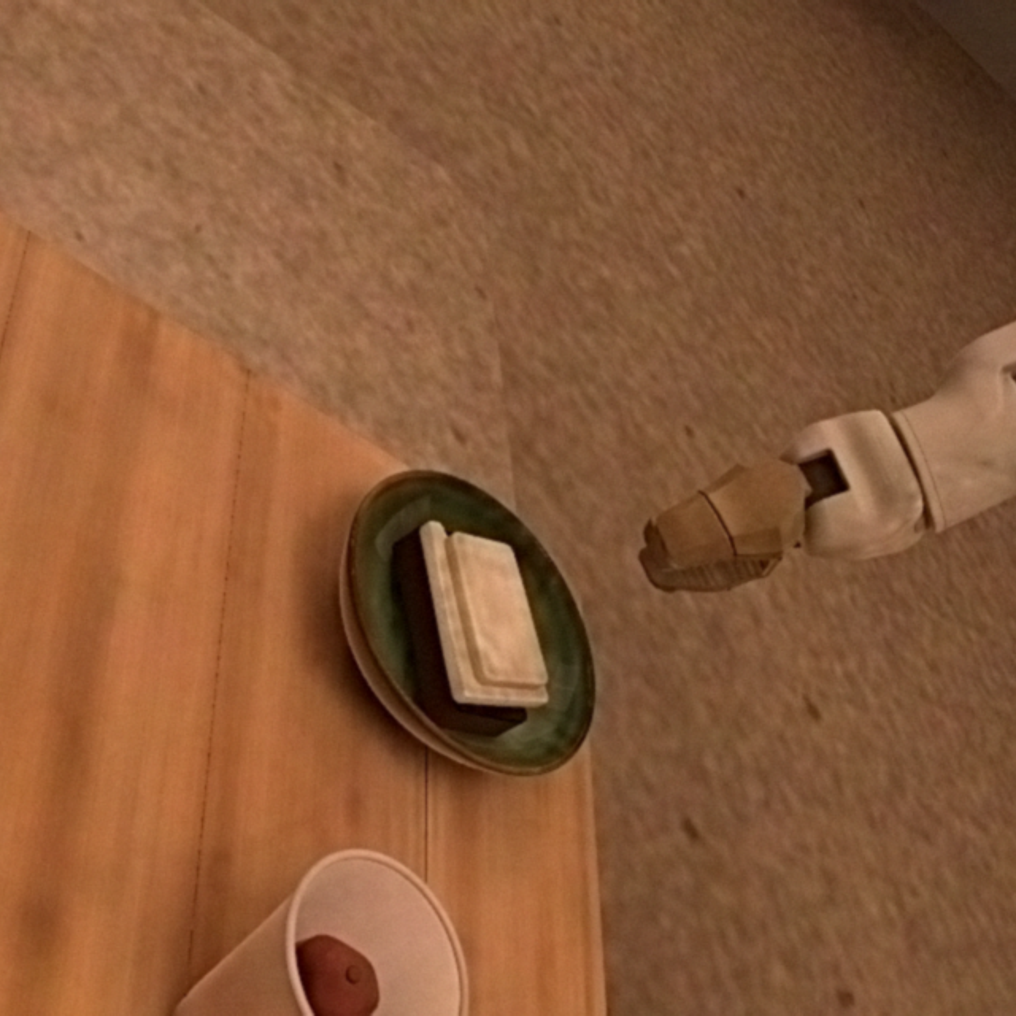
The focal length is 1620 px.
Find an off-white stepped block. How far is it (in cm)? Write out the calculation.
Location: (480, 578)
Endpoints: (469, 535), (503, 706)
Size in the image = √((503 − 469)² + (706 − 535)²) = 174 px
True size ≈ 10.7 cm
Distance = focal length × true size / size in the image = 1620 × 10.7 / 174 = 99.6 cm
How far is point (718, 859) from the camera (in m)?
1.97
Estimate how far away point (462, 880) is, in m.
0.94
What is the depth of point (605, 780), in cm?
187.8
